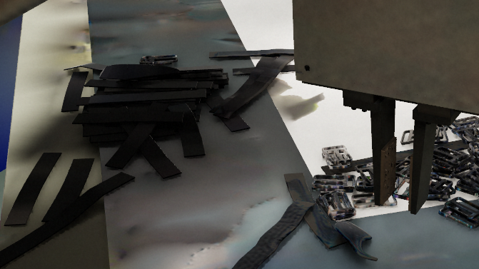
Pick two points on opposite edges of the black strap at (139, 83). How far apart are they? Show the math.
Actual size ≈ 11.1 cm
Edge pixels: (85, 83), (196, 85)
Apparent size = √((196 − 85)² + (85 − 83)²) = 111 px
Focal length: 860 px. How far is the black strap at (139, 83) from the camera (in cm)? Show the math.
Distance from the camera = focal length × actual size ÷ apparent size = 860 × 11.1 ÷ 111 = 86.0 cm
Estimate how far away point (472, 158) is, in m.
0.74
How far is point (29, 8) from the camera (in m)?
0.41
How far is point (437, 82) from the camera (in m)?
0.55
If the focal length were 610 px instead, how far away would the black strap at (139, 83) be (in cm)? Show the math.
Distance from the camera = focal length × actual size ÷ apparent size = 610 × 11.1 ÷ 111 = 61.0 cm
